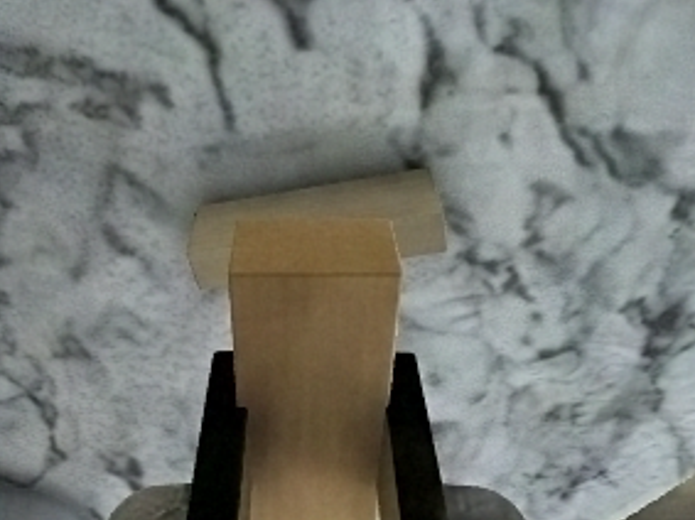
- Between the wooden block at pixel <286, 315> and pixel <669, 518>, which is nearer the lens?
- The wooden block at pixel <286, 315>.
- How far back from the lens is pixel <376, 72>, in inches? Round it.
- About 7in.
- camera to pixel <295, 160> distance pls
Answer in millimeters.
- About 205mm.
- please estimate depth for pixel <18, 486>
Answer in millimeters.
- About 301mm.
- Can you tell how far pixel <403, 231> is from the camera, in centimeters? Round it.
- About 19cm.
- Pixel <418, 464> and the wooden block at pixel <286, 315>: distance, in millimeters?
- About 30mm.
